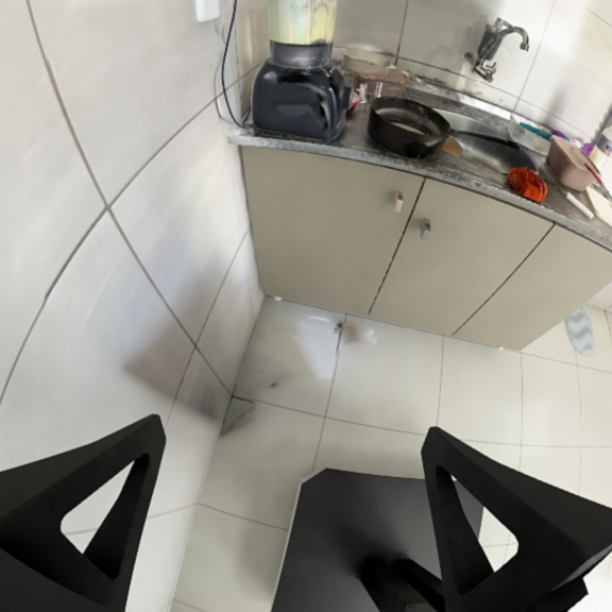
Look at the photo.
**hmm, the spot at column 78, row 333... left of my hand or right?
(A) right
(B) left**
(B)

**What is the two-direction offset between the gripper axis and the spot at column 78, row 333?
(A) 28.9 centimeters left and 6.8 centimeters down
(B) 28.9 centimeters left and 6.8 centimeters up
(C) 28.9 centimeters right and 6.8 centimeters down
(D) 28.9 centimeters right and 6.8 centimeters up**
(A)

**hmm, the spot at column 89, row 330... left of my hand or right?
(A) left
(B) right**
(A)

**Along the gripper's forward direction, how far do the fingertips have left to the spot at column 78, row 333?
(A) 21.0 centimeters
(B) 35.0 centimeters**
(A)

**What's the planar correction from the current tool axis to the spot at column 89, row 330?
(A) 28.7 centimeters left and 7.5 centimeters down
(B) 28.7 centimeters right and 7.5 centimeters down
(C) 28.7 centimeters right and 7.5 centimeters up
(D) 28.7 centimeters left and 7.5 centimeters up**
(A)

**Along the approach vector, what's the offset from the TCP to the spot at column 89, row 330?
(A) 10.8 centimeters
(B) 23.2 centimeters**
(B)

